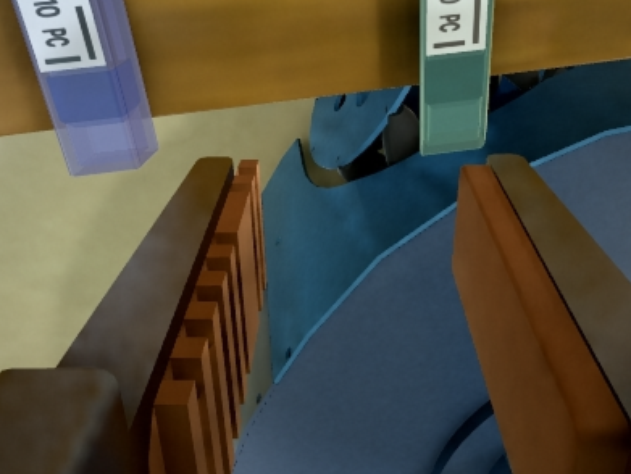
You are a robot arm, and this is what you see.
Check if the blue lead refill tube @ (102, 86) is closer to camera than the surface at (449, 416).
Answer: Yes
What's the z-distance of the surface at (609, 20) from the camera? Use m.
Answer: 0.079 m
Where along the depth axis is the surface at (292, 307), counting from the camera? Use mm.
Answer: 387 mm
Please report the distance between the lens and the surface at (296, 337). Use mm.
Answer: 366 mm
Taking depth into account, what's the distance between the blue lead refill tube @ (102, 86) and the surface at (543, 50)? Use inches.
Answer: 2.2 in
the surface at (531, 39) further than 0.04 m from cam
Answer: Yes
